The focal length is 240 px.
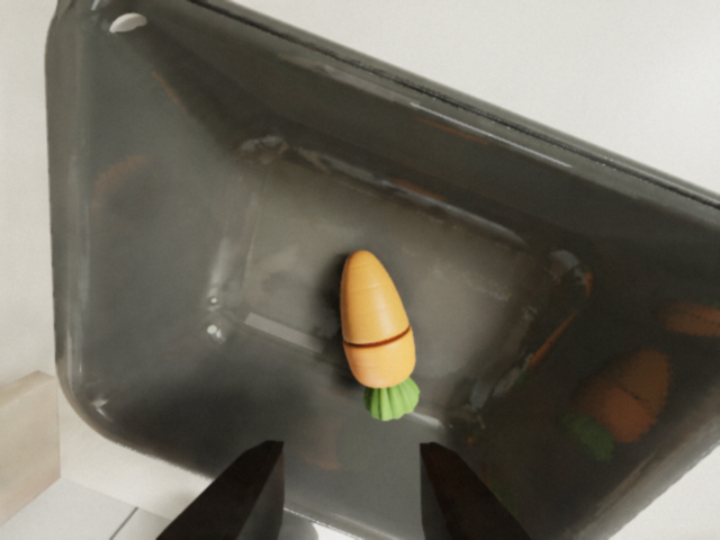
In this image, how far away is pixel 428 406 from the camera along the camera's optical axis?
0.165 m

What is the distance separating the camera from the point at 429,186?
0.120 meters

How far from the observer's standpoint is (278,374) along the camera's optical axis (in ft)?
0.521

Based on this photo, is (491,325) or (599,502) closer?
(599,502)

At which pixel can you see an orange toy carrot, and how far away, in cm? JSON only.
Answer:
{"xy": [372, 300], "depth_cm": 11.6}

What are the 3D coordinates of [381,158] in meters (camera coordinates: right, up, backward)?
(0.010, 0.052, -0.114)

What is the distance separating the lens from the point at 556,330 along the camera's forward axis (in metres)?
0.132

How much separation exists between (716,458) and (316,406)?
0.553ft

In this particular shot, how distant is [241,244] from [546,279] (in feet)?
0.577

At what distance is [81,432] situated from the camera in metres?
0.123

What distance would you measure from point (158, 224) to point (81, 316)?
0.150ft

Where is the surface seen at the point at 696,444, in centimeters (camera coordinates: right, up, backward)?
(11.2, -5.8, -8.1)

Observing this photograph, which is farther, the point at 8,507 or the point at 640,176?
the point at 8,507

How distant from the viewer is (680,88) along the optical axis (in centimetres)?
6.1

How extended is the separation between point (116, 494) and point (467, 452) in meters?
0.203

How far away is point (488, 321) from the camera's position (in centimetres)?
14.5

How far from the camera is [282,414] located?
14.1 centimetres

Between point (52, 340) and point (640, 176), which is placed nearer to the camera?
point (640, 176)
